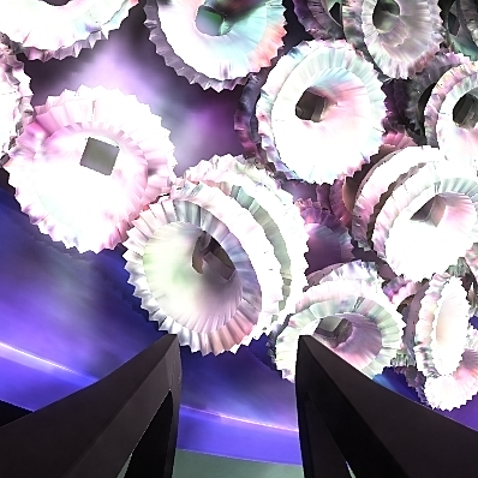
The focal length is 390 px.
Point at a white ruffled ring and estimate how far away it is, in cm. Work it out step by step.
Location: (237, 306)
Endpoints: (151, 204), (254, 336)
Apparent span = √((254 - 151)² + (336 - 204)²) = 167 px
Physical span ≈ 5.6 cm
Distance from the camera = focal length · physical span / apparent span = 390 · 5.6 / 167 = 13.1 cm
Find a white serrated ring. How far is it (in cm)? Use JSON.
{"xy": [328, 135], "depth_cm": 17.8}
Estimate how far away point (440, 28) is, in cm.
16.6
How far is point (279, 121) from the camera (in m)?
0.152
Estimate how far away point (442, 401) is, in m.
0.251
